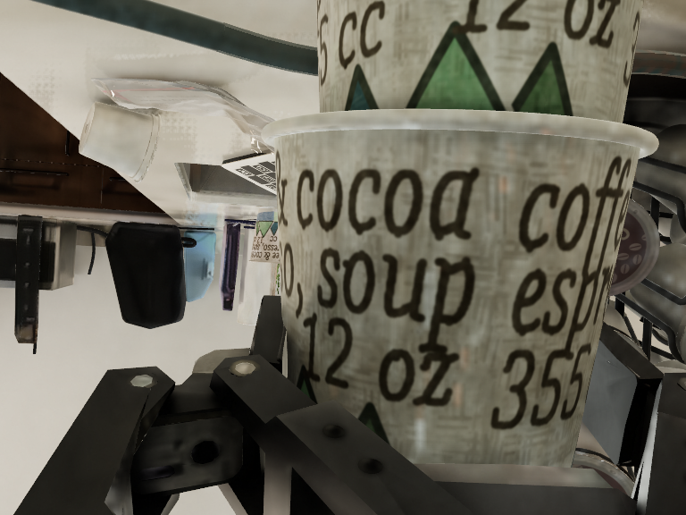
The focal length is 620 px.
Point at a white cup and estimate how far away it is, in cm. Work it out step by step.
Pixel: (113, 129)
Edge pixels: (111, 168), (127, 110)
Size in the image = √((127 - 111)² + (168 - 110)²) = 60 px
Real size ≈ 4.2 cm
Depth = focal length × real size / size in the image = 620 × 4.2 / 60 = 43.4 cm
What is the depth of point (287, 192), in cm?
13.3
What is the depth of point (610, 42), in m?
0.122
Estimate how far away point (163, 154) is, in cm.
64.2
